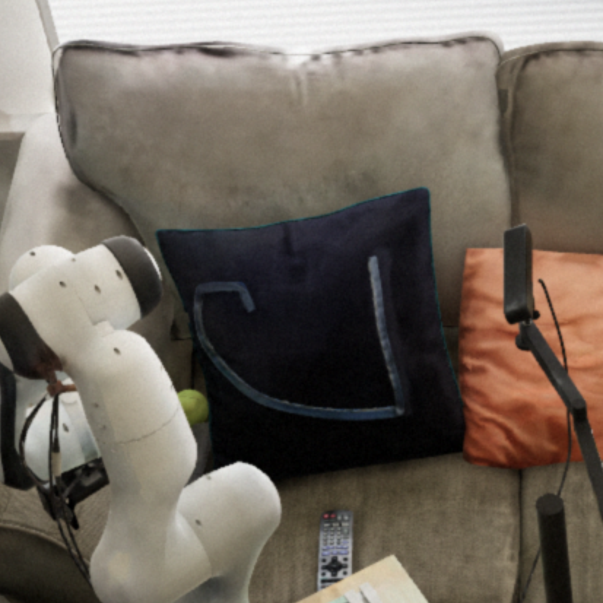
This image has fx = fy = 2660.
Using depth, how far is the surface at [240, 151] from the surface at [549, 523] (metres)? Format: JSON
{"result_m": 1.37}

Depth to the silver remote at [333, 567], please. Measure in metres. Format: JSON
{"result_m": 4.00}

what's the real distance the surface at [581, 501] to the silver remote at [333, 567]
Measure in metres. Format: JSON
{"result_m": 0.39}

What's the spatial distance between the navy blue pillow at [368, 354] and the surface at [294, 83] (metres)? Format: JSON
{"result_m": 0.45}

